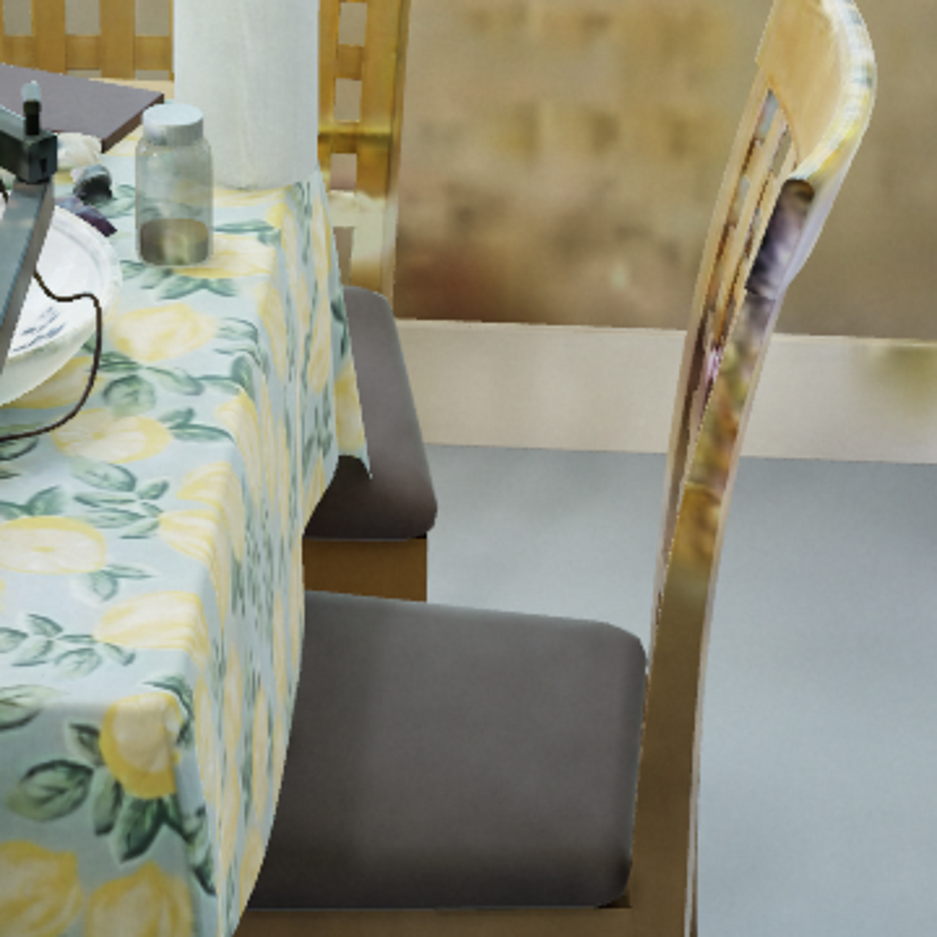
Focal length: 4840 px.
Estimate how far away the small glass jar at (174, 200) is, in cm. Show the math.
Physical size ≈ 8.4 cm
Opposite edges: (174, 149), (174, 268)
Size in the image = 268 - 149 = 119 px
Distance = focal length × physical size / size in the image = 4840 × 8.4 / 119 = 341.6 cm
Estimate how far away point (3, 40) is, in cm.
396.4
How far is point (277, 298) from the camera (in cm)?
327.2
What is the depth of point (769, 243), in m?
2.96
